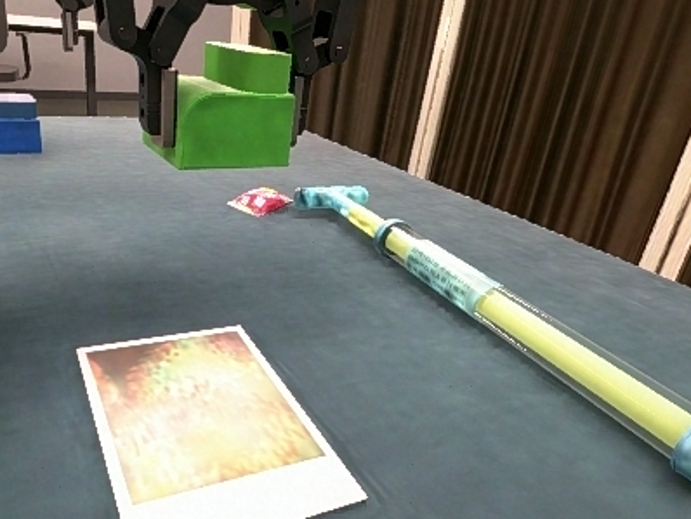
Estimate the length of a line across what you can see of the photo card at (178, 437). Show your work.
Real size ~ 9.0 cm
Edge pixels: (106, 460), (296, 401)
Size in pixels = sqrt((296 - 106)**2 + (460 - 401)**2) = 199 px
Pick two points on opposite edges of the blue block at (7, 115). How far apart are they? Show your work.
Real size ~ 6.8 cm
Edge pixels: (7, 94), (7, 154)
Size in pixels = 154 - 94 = 60 px
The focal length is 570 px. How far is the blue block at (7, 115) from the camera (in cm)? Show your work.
Distance from the camera = focal length * real size / size in pixels = 570 * 6.8 / 60 = 64.6 cm
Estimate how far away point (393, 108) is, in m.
1.214
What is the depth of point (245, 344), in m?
0.315
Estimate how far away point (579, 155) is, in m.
0.965
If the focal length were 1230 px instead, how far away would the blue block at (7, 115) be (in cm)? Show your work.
Distance from the camera = focal length * real size / size in pixels = 1230 * 6.8 / 60 = 139.4 cm
